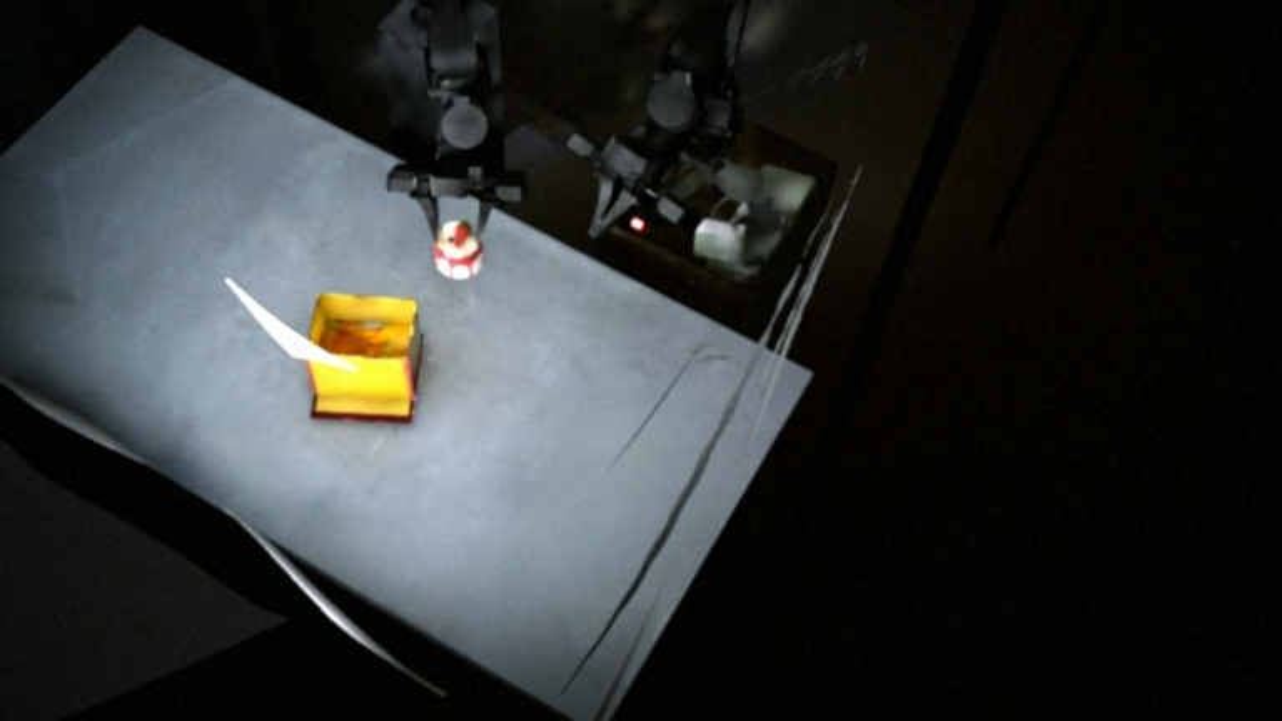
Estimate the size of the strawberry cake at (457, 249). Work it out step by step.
Actual size: about 7.9 cm
Edge pixels: (454, 222), (462, 278)
Size in pixels = sqrt((462 - 454)^2 + (278 - 222)^2) = 57 px
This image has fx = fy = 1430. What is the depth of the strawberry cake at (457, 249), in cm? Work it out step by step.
Depth = focal length * actual size / size in pixels = 1430 * 7.9 / 57 = 198.2 cm
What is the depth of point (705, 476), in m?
1.932
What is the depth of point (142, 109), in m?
2.191
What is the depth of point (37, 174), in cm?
212.0
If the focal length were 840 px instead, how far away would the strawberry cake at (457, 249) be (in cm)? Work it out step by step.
Depth = focal length * actual size / size in pixels = 840 * 7.9 / 57 = 116.4 cm
